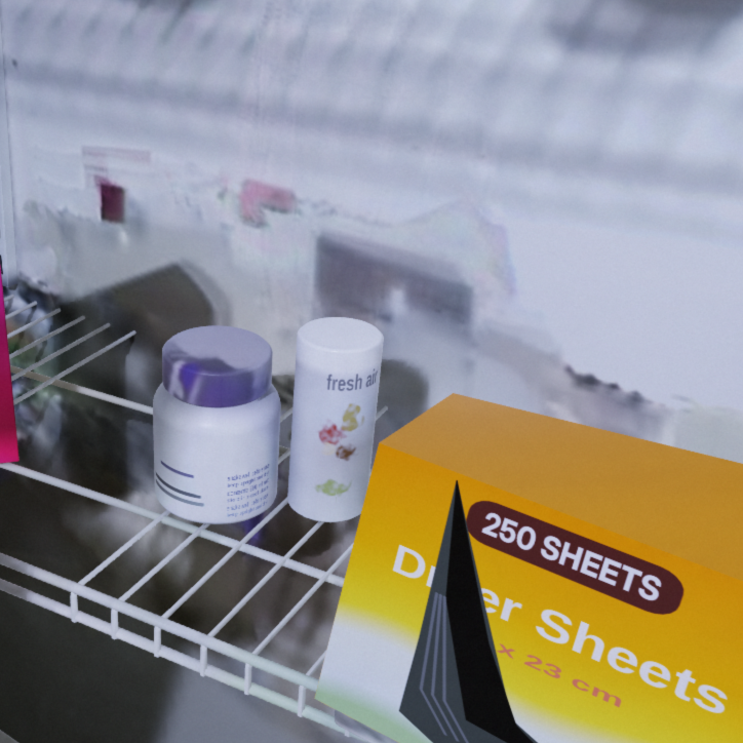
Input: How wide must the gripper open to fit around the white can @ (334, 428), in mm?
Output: 48 millimeters
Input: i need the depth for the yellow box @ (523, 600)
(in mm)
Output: 416 millimeters
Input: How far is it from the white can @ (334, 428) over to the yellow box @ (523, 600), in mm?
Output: 236 millimeters
